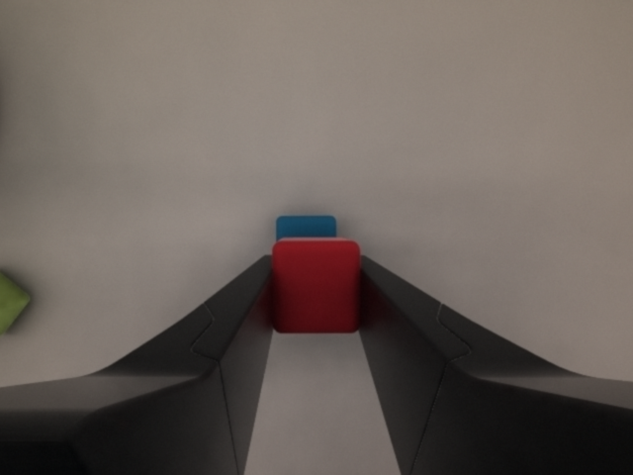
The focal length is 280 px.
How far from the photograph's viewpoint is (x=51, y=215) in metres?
0.135

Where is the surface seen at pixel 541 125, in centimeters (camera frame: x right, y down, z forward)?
(11.5, -5.8, 15.1)

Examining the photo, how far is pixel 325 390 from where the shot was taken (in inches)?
5.77

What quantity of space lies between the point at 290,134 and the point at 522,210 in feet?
0.417

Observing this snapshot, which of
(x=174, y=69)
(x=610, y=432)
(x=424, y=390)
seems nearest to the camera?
(x=610, y=432)

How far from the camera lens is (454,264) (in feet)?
0.492

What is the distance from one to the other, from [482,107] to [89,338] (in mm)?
238

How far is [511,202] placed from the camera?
0.496 feet

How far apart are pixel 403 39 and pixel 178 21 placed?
0.116 meters

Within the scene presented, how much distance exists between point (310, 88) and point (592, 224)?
0.534ft

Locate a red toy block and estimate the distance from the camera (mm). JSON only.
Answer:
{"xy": [308, 307], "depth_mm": 76}

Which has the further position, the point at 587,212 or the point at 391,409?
the point at 587,212

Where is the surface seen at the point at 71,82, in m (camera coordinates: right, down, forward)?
(-0.127, -0.080, 0.135)

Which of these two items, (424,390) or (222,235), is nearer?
(424,390)

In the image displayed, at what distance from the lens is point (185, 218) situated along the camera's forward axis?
0.140 m

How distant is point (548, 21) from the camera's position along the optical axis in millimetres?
151

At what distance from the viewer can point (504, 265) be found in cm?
15.2

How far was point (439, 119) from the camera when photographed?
148 mm
